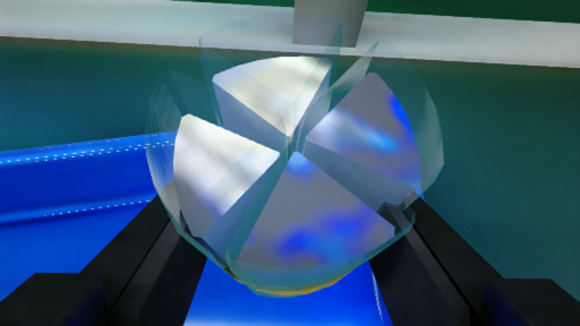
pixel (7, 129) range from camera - 18.5 centimeters
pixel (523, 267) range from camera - 16.1 centimeters
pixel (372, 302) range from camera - 15.0 centimeters
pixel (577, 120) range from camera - 19.9 centimeters
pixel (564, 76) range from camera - 21.4 centimeters
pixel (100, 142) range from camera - 14.7 centimeters
